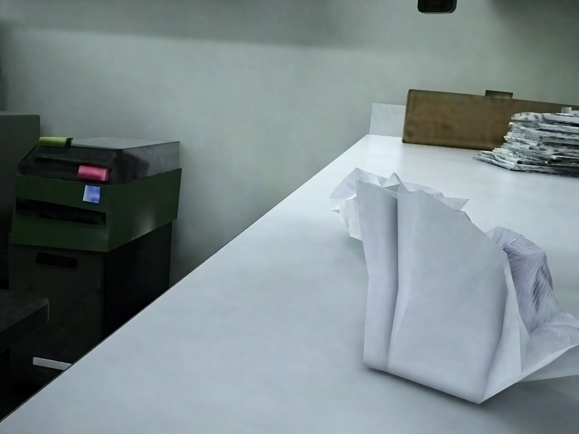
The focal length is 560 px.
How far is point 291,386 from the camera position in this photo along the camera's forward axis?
15.5cm

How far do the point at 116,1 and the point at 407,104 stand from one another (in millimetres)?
1093

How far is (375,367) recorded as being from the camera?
167 mm

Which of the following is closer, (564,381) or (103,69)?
(564,381)

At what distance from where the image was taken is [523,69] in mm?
1690

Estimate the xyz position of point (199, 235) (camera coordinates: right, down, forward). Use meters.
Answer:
(-0.321, 0.065, 1.983)

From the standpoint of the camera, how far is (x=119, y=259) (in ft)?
5.287

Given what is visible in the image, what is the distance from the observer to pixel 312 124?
6.029 ft

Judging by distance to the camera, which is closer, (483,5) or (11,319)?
(11,319)

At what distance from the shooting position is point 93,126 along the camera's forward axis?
6.505 feet

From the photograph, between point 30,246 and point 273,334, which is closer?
point 273,334

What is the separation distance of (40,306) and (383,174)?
0.413 meters

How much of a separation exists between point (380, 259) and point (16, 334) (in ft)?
1.275

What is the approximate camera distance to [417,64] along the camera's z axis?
68.64 inches

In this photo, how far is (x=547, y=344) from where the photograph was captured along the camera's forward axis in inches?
5.16

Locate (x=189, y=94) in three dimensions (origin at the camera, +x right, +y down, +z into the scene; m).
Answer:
(-0.339, -0.418, 1.896)

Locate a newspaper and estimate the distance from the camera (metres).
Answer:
[513,164], 0.907 metres

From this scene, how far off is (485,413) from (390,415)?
0.088ft
